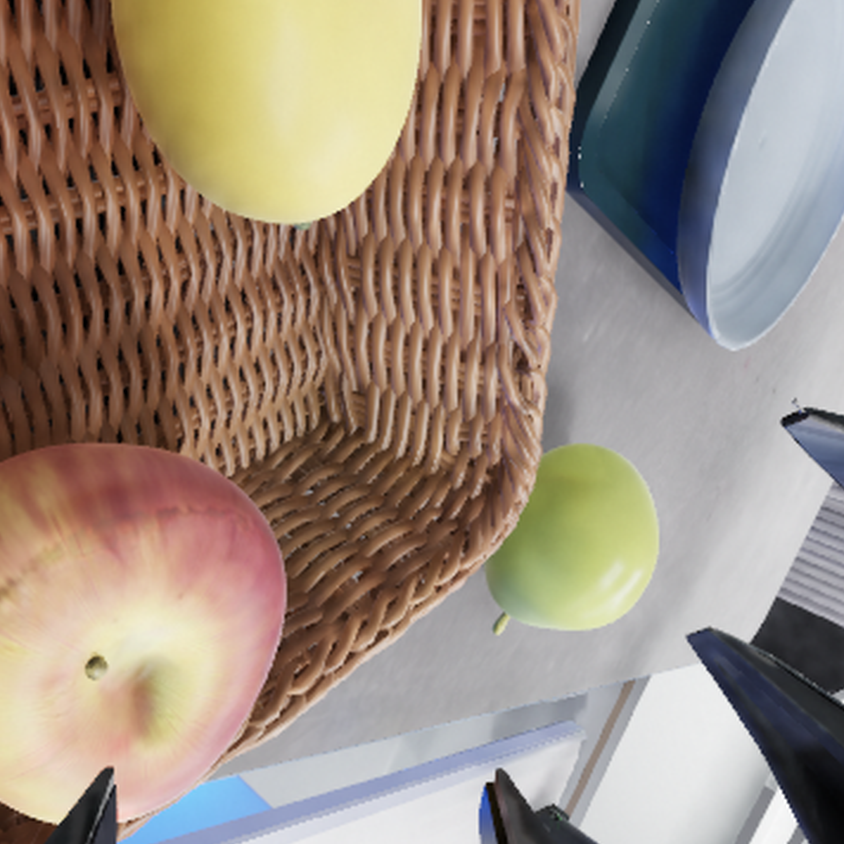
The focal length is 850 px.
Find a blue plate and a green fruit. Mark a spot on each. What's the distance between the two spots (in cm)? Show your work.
Blue plate: pixel (781, 86), depth ≈ 40.4 cm
Green fruit: pixel (570, 539), depth ≈ 33.8 cm
Offset in the image plane ≈ 24.0 cm
Depth offset = 40.4 - 33.8 = 6.6 cm
Straight-line distance = √(offset in the image plane² + depth offset²) = √(24.0² + 6.6²) = 24.9 cm
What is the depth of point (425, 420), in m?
0.25
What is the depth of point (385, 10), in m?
0.14
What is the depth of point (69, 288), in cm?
18.3
